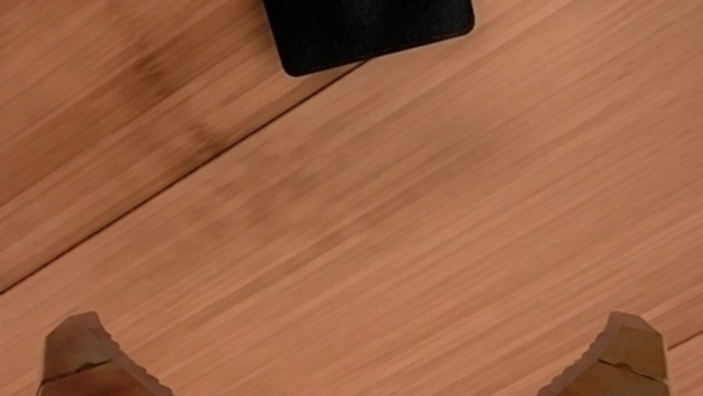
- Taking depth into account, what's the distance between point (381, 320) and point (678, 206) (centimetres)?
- approx. 11.6 cm
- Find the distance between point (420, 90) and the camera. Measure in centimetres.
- approx. 27.8 cm
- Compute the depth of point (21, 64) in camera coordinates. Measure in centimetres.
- approx. 27.5 cm
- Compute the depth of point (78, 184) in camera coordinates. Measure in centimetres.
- approx. 29.0 cm
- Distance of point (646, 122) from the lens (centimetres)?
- approx. 28.2 cm
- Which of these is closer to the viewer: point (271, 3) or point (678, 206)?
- point (271, 3)
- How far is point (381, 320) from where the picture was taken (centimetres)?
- approx. 30.8 cm
